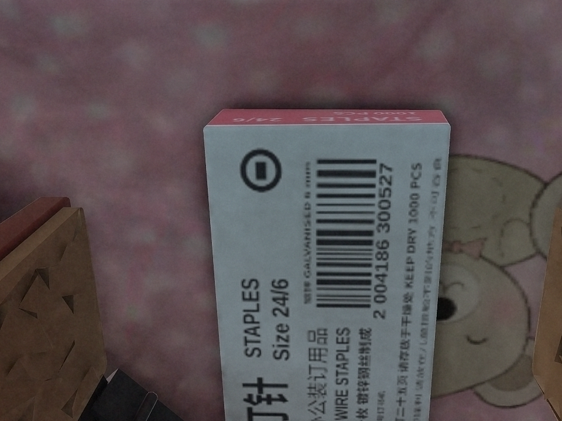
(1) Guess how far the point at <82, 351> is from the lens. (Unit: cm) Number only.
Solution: 6.8
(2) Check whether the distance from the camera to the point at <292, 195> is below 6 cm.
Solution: No.
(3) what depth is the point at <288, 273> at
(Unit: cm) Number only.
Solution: 9.8
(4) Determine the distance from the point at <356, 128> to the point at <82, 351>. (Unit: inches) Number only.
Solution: 1.9
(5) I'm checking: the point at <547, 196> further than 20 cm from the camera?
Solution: No.
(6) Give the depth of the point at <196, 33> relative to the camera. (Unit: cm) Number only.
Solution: 10.1
